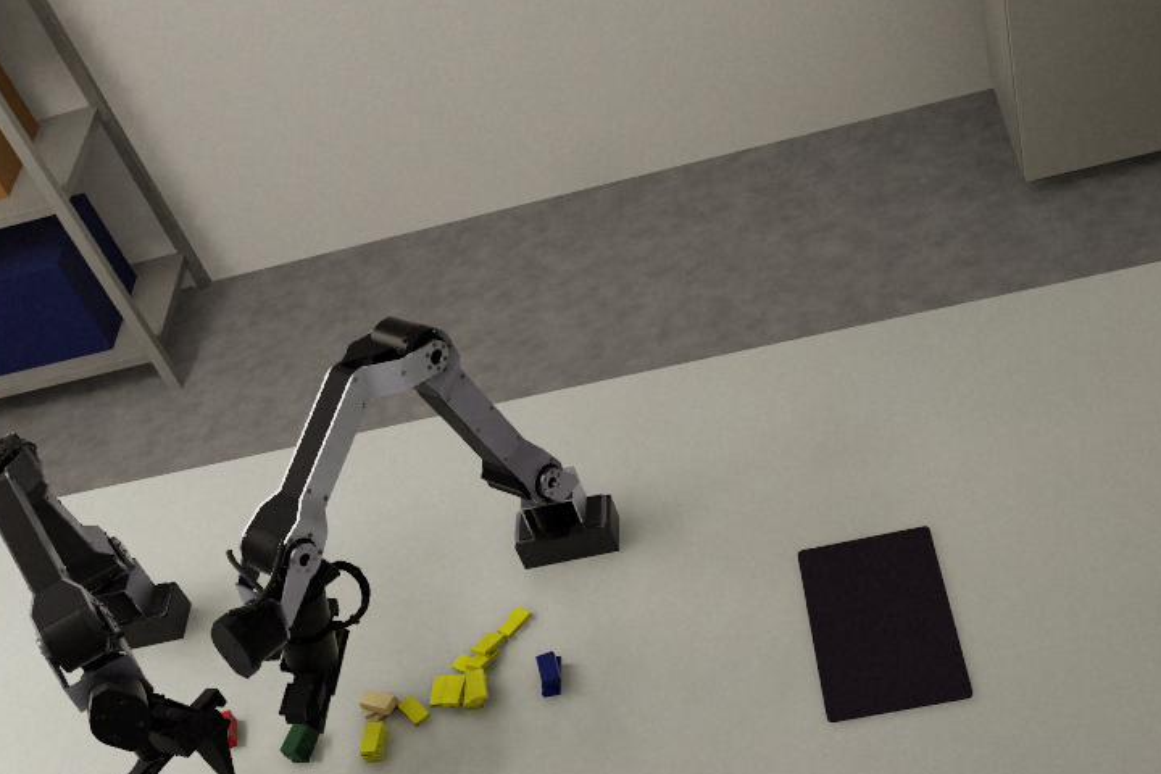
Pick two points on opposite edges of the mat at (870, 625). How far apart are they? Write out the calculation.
Real span: about 15.6 cm
Opposite edges: (812, 636), (951, 611)
Span in pixels = sqrt((951 - 812)^2 + (636 - 611)^2) = 141 px
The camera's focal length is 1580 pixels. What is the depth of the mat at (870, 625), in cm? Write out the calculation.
Depth = focal length * real span / span in pixels = 1580 * 15.6 / 141 = 174.8 cm
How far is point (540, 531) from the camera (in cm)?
193.9
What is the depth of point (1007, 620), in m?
1.726
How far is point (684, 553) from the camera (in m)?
1.917
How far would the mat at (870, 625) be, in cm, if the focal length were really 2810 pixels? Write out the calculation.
Depth = focal length * real span / span in pixels = 2810 * 15.6 / 141 = 310.9 cm
